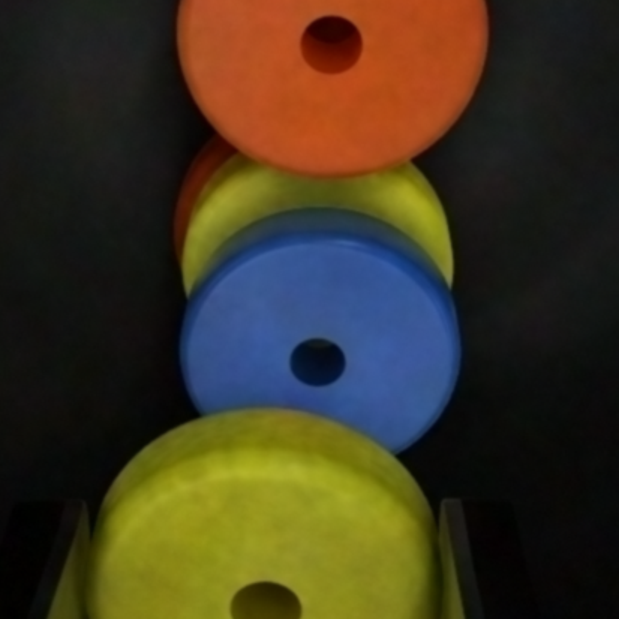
tip-to-orange disc at 248,48 offset (metres; positive means left and up and forward): (0.003, 0.045, 0.038)
tip-to-blue disc at 394,346 offset (metres; use signs: + is left and up and forward): (-0.015, 0.004, 0.037)
